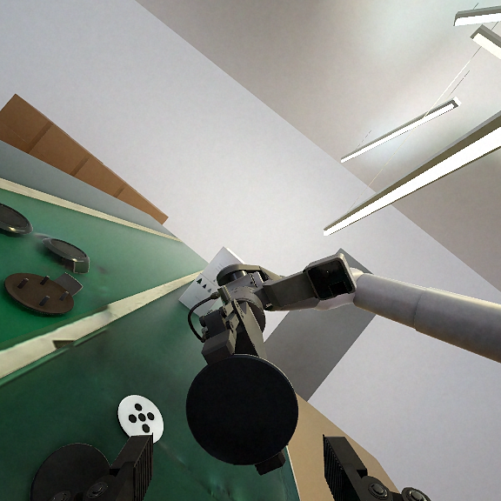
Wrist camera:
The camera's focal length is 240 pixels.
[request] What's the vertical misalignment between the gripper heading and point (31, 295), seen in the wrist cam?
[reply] up 1.6 inches
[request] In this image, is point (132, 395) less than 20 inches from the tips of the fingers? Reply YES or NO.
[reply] YES
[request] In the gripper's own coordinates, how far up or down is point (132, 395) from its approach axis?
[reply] down 3.4 inches
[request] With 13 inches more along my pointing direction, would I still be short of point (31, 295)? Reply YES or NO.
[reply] NO
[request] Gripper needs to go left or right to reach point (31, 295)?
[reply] left
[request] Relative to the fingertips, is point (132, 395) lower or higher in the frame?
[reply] higher
